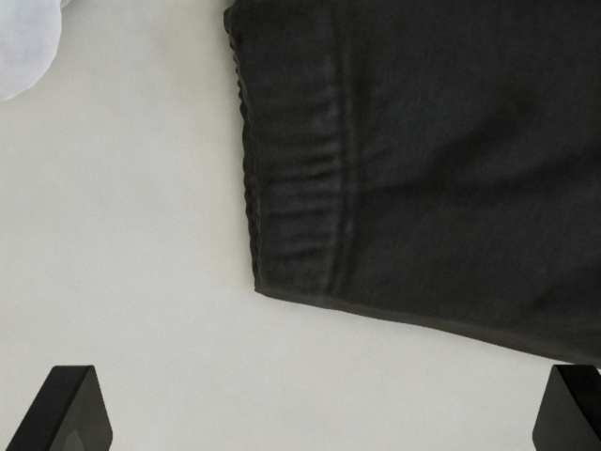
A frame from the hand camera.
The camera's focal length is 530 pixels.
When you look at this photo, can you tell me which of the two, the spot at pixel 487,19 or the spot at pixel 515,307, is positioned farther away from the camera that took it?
The spot at pixel 515,307
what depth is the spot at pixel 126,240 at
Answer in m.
0.219m
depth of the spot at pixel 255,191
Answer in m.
0.189m
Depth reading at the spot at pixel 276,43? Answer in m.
0.152m
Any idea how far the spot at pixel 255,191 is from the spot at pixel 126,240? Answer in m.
0.066m
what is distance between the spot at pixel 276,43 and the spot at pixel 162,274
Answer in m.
0.120m
